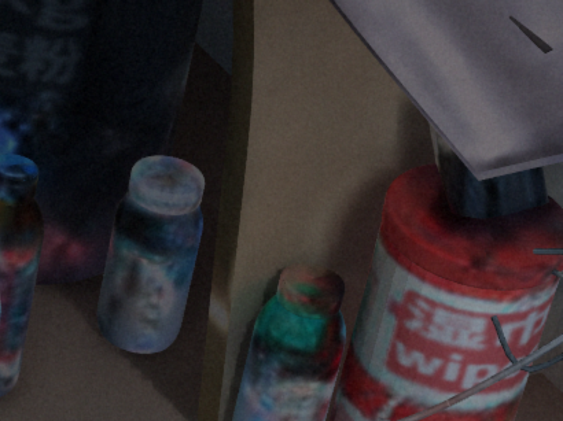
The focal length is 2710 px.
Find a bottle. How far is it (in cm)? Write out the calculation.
Position in the image: (279, 342)
Opposite edges: (250, 346), (339, 369)
Span in pixels = sqrt((339 - 250)**2 + (369 - 346)**2) = 92 px
True span ~ 4.7 cm
Depth = focal length * true span / span in pixels = 2710 * 4.7 / 92 = 138.4 cm
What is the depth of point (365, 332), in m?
1.37
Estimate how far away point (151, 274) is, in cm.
147.8
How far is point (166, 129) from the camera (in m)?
1.53
